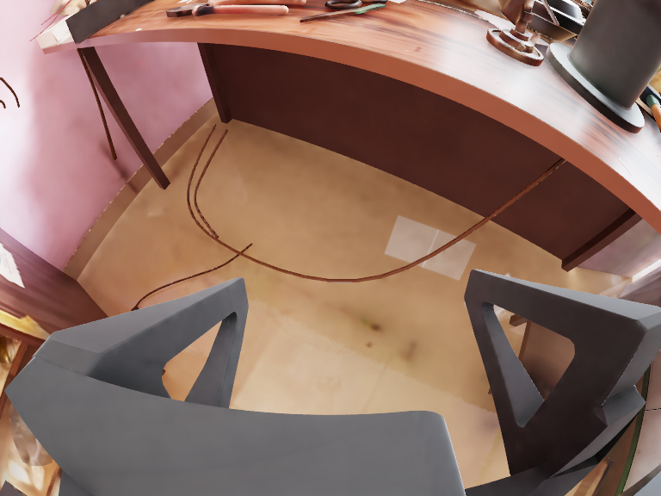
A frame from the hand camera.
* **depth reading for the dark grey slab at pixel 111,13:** 302mm.
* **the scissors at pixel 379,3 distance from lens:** 254mm.
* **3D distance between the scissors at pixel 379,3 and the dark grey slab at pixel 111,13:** 489mm.
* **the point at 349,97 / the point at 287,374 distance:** 891mm.
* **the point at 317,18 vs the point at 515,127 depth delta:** 38mm.
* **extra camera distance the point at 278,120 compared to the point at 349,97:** 257mm.
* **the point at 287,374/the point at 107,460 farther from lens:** The point at 287,374.
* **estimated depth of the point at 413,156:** 970mm.
